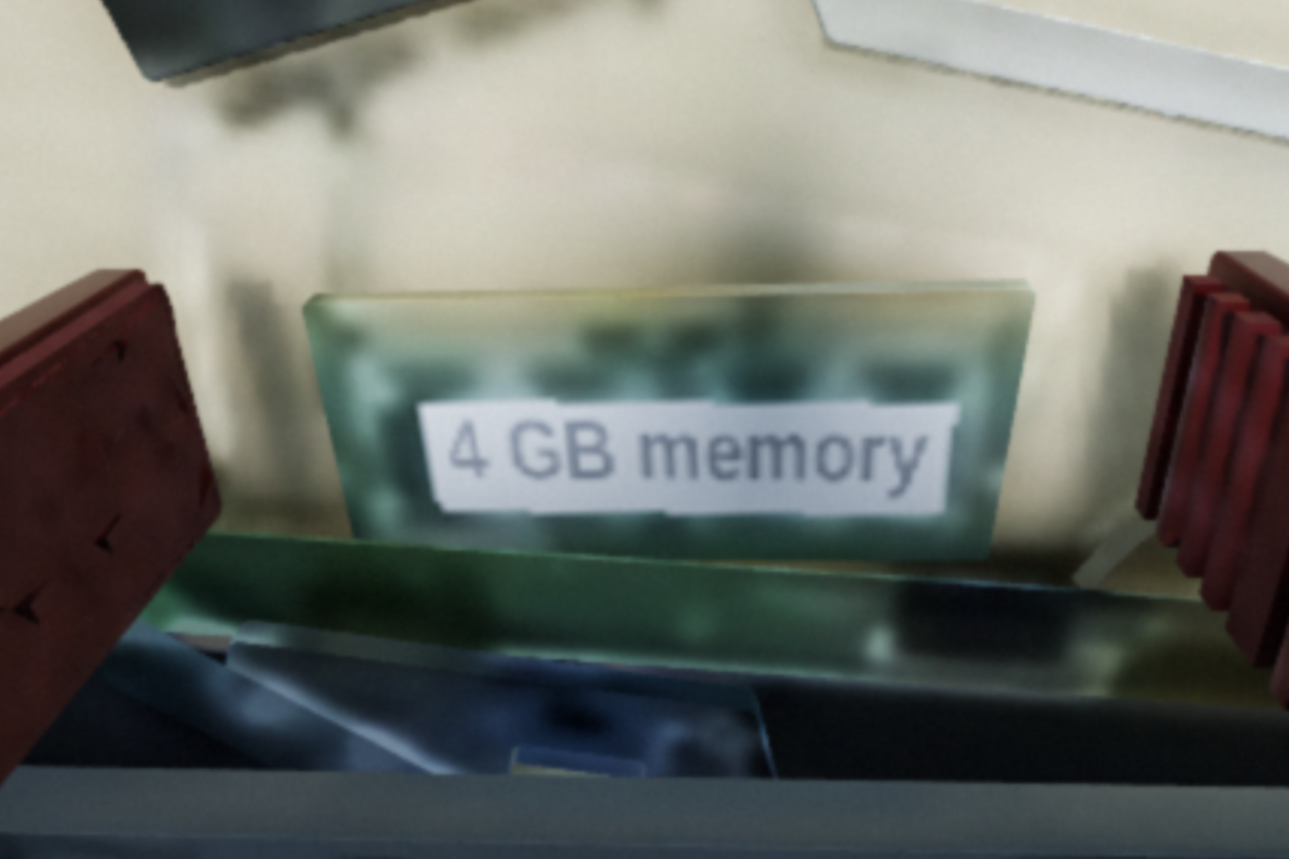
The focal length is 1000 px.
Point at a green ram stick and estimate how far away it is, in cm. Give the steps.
Location: (754, 373)
Opposite edges: (326, 418), (1012, 418)
Size in pixels = 1012 - 326 = 686 px
Actual size ~ 6.7 cm
Distance from the camera = focal length * actual size / size in pixels = 1000 * 6.7 / 686 = 9.8 cm
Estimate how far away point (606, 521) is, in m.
0.10
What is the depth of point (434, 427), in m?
0.10
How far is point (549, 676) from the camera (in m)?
0.11
